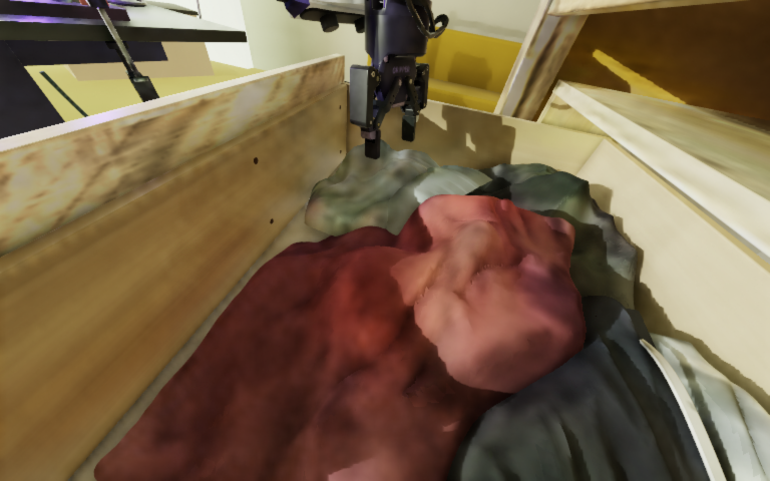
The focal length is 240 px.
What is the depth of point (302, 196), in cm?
37.1
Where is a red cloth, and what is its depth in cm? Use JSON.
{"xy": [395, 395], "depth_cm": 14.6}
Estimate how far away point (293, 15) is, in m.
0.260
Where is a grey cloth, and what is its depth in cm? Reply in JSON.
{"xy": [346, 201], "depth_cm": 32.7}
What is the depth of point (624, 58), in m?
0.394
